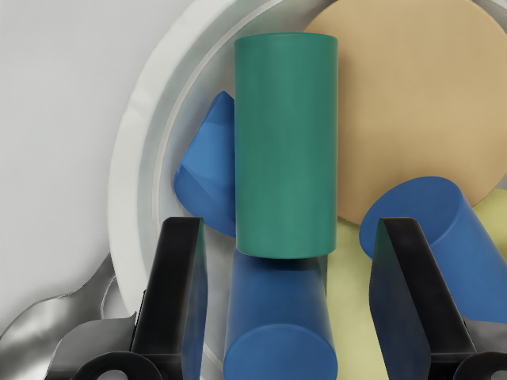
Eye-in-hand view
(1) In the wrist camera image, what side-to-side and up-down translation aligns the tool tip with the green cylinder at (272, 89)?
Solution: 2 mm to the left / 16 mm up.
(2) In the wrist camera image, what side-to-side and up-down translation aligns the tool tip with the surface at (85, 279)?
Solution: 68 mm to the left / 64 mm down.
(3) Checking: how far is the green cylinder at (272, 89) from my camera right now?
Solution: ~152 mm.
